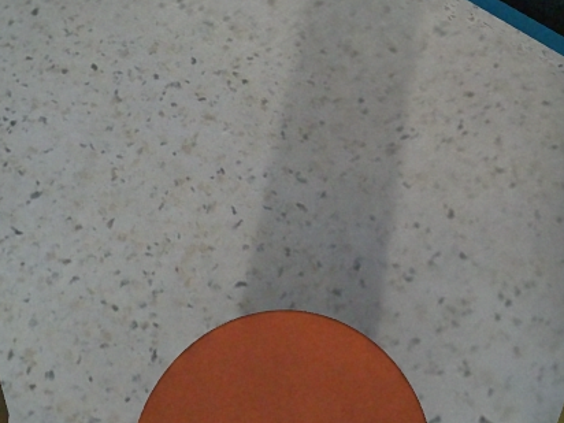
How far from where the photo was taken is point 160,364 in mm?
203

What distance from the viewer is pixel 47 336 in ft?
0.680

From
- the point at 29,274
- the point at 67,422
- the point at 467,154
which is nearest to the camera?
the point at 67,422

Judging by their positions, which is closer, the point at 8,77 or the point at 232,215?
the point at 232,215

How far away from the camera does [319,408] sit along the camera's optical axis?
94 mm

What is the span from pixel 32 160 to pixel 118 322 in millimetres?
80

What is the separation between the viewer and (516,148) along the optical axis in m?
0.238

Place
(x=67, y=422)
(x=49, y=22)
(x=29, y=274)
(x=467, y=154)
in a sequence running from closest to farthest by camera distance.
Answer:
(x=67, y=422) < (x=29, y=274) < (x=467, y=154) < (x=49, y=22)

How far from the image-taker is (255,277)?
21.6cm

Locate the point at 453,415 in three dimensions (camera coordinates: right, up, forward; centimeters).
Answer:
(6.2, -7.3, 19.5)

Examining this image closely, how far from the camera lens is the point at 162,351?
0.672ft

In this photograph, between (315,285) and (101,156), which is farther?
(101,156)

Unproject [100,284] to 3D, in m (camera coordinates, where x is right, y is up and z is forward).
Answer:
(-0.069, -0.028, 0.215)

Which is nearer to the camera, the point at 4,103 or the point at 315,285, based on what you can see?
the point at 315,285

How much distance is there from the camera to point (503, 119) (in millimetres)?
244

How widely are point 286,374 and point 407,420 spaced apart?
2.2 cm

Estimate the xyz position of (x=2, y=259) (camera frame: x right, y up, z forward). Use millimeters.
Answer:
(-108, -18, 219)

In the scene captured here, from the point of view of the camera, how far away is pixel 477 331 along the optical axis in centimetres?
20.7

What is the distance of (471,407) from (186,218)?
5.11 inches

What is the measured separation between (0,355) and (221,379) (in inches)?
5.66

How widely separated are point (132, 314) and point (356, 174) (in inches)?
4.16

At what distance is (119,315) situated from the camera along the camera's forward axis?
0.210 metres

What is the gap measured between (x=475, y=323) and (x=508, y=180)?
6.5cm
